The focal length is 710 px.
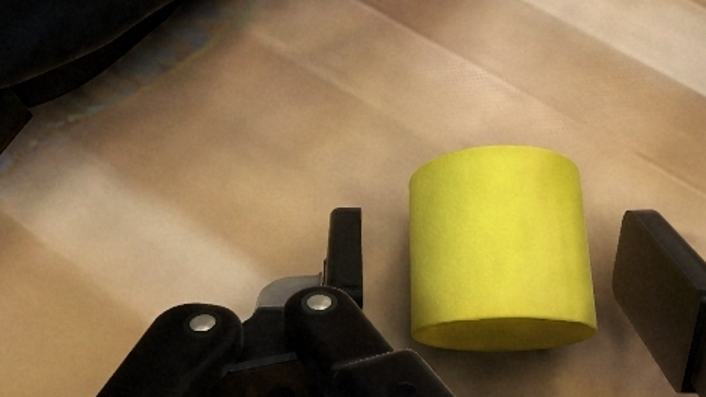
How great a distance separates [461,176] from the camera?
145 mm

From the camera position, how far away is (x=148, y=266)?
0.575 feet

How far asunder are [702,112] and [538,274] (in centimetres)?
8.8

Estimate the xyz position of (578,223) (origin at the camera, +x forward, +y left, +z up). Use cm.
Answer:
(14.6, -4.6, -0.5)

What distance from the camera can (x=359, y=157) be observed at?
18.6 cm

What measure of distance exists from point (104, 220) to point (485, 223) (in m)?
0.098

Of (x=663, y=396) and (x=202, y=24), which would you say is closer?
(x=663, y=396)

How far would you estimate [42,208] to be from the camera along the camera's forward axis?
0.594 ft

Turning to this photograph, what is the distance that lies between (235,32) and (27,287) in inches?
3.44

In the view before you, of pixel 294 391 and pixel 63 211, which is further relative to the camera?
pixel 63 211

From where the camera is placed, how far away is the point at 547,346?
16.0cm

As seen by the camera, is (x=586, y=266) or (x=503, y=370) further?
(x=503, y=370)

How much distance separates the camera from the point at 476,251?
5.45 inches

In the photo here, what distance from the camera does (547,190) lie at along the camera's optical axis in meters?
0.143

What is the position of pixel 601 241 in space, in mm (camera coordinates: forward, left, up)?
(178, -62, -11)

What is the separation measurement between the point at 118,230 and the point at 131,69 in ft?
0.154

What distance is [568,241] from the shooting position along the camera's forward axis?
5.56 inches
